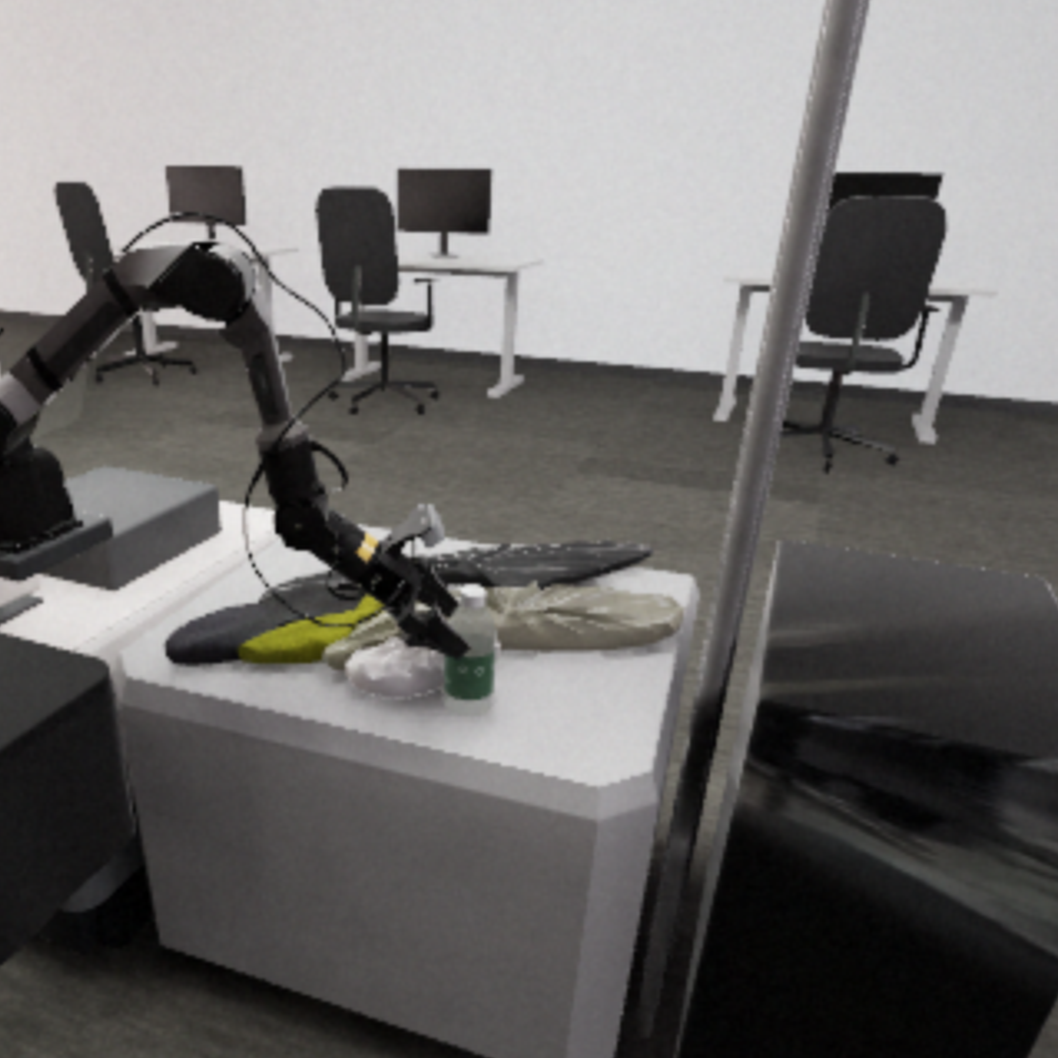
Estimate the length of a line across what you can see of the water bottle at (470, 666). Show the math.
Actual size ≈ 16.4 cm
Endpoints: (470, 584), (470, 716)
Size in the image = 716 − 584 = 132 px
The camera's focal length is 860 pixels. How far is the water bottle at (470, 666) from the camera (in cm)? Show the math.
Distance = focal length × actual size ÷ size in the image = 860 × 16.4 ÷ 132 = 106.8 cm
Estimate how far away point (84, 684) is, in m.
0.753
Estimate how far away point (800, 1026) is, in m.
1.037
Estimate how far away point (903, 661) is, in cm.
96.9
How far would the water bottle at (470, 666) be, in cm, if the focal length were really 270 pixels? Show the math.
Distance = focal length × actual size ÷ size in the image = 270 × 16.4 ÷ 132 = 33.5 cm
